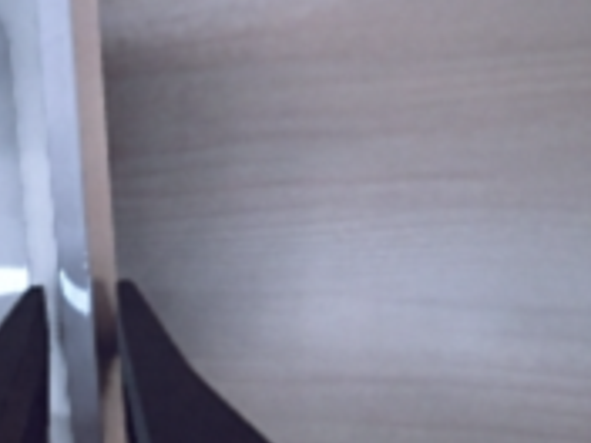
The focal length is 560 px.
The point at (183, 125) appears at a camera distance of 14.4 centimeters.
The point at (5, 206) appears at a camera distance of 13.8 centimeters.
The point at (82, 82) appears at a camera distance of 8.2 centimeters.
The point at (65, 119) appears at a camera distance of 7.9 centimeters.
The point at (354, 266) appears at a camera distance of 15.5 centimeters.
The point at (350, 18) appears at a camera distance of 13.9 centimeters.
